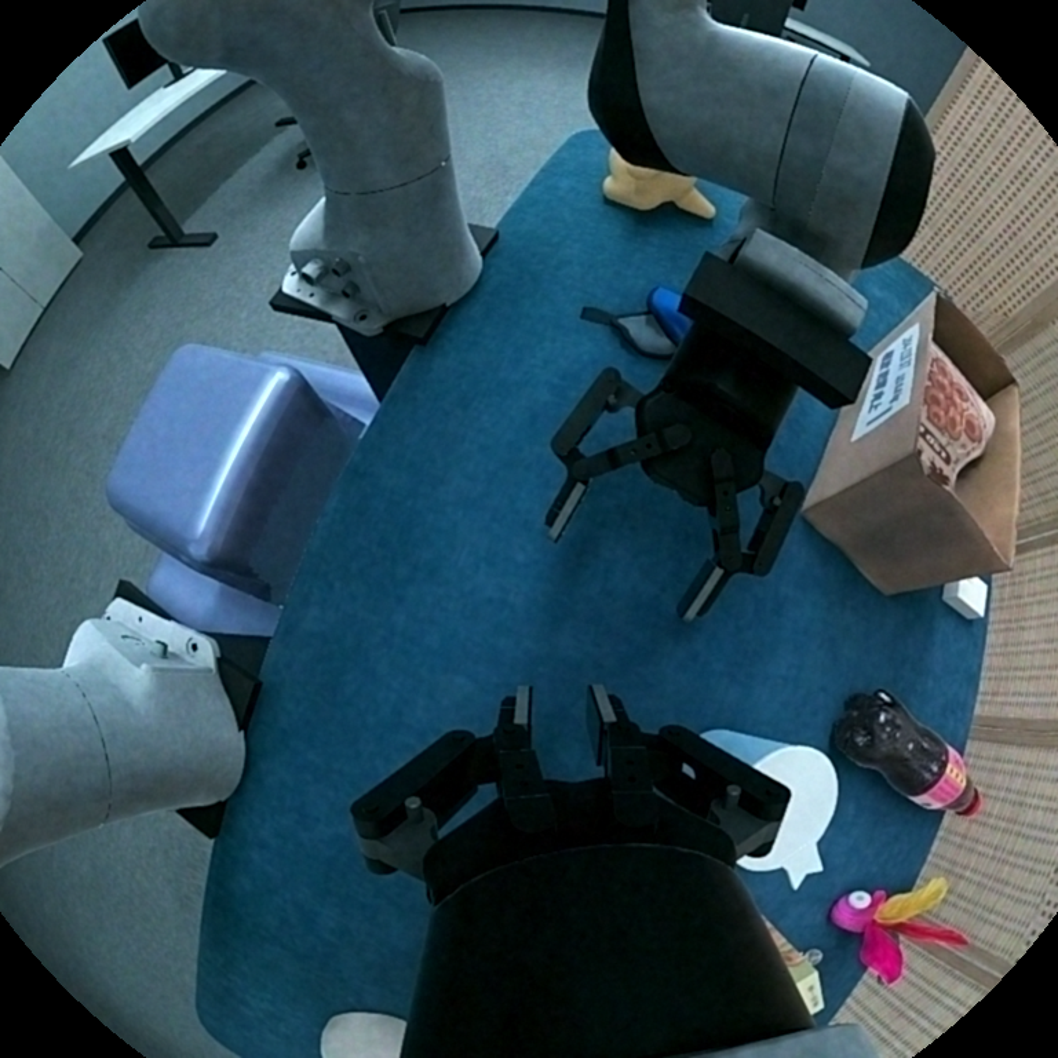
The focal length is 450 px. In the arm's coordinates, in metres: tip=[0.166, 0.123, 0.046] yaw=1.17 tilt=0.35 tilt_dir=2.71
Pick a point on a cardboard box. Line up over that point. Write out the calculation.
Cardboard box: pixel (918, 524)
Where the gripper would land: (545, 683)
Gap right in the image ≈ 0.279 m
Gap up in the image ≈ 0.099 m
Image right, in the arm's axes = (cos(yaw), sin(yaw)) = (cos(1.17), sin(1.17)) = (0.390, 0.921)
Image up, in the arm's axes = (-sin(yaw), cos(yaw)) = (-0.921, 0.390)
Move = gap right · image right + gap up · image up = 0.279 · (0.390, 0.921) + 0.099 · (-0.921, 0.390) = (0.018, 0.296) m
Goal = tip + move = (0.166, 0.123) + (0.018, 0.296) = (0.184, 0.419) m
Length of the move = √(0.018² + 0.296²) = 0.297 m
Lined up before the move (within 0.02 m)? 0.297 ≥ 0.02, so no
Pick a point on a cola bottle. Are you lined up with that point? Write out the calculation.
Cola bottle: pixel (911, 755)
Where the gripper would land: (545, 683)
Gap right in the image ≈ 0.304 m
Gap up in the image ≈ -0.089 m
Image right, in the arm's axes = (cos(yaw), sin(yaw)) = (cos(1.17), sin(1.17)) = (0.390, 0.921)
Image up, in the arm's axes = (-sin(yaw), cos(yaw)) = (-0.921, 0.390)
Move = gap right · image right + gap up · image up = 0.304 · (0.390, 0.921) + (-0.089) · (-0.921, 0.390) = (0.201, 0.245) m
Goal = tip + move = (0.166, 0.123) + (0.201, 0.245) = (0.367, 0.368) m
Length of the move = √(0.201² + 0.245²) = 0.317 m
Lined up (within 0.02 m)? 0.317 ≥ 0.02, so no
